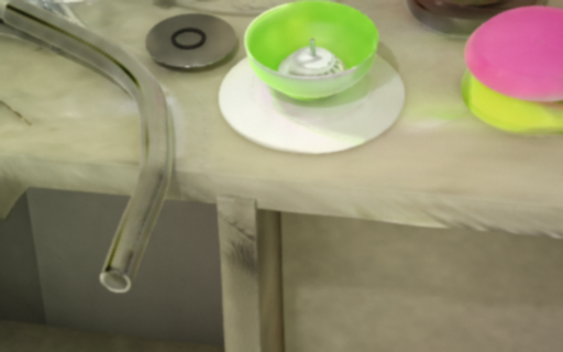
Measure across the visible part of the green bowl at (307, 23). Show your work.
Physical span ≈ 15.4 cm
Opposite edges: (246, 50), (375, 50)
Span in the image = 375 - 246 = 129 px
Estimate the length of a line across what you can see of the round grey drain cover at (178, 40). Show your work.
Physical span ≈ 11.4 cm
Opposite edges: (145, 40), (236, 40)
Span in the image = 236 - 145 = 91 px
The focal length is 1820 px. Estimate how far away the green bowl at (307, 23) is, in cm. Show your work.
Depth = focal length · physical span / span in the image = 1820 · 15.4 / 129 = 217.3 cm
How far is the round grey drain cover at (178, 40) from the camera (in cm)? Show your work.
Depth = focal length · physical span / span in the image = 1820 · 11.4 / 91 = 228.0 cm
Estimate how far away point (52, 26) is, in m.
2.248
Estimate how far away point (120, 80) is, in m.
2.197
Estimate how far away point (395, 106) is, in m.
2.175
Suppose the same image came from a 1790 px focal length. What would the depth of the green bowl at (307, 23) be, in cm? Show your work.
Depth = focal length · physical span / span in the image = 1790 · 15.4 / 129 = 213.7 cm
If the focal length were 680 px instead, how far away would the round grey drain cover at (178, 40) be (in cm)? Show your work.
Depth = focal length · physical span / span in the image = 680 · 11.4 / 91 = 85.2 cm
